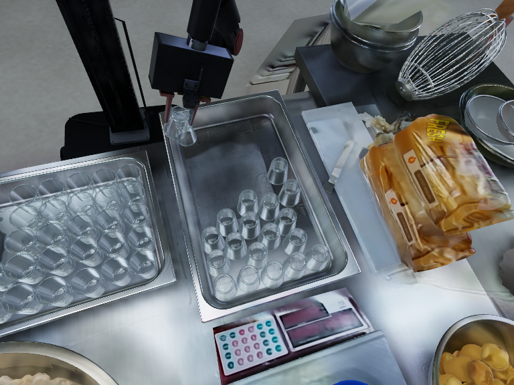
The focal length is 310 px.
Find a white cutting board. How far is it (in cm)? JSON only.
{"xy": [326, 134], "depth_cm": 89.7}
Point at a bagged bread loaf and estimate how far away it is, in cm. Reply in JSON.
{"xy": [462, 201], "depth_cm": 57.7}
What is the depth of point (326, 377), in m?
0.518
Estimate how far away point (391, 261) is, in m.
0.728
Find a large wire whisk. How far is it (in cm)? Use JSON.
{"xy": [409, 90], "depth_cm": 95.0}
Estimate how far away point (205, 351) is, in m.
0.598
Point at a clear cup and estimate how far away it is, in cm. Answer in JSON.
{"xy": [180, 129], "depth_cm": 66.3}
